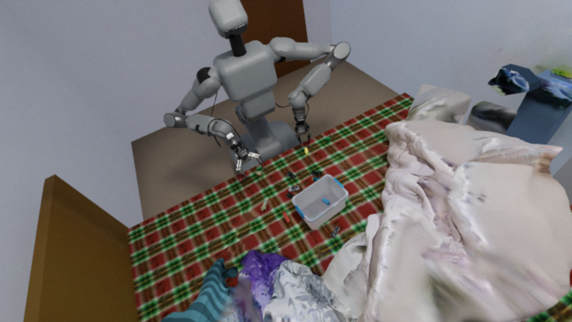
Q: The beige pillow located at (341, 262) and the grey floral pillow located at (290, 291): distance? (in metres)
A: 0.22
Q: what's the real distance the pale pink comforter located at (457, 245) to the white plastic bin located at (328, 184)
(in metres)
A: 0.71
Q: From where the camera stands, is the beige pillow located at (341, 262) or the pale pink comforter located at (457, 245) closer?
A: pale pink comforter
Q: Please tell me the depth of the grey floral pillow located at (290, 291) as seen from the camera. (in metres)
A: 1.05
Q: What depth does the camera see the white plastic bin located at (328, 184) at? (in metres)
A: 1.51
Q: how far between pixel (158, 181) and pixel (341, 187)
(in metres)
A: 1.91
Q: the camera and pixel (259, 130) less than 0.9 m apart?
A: No.
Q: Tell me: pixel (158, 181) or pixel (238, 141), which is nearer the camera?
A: pixel (238, 141)
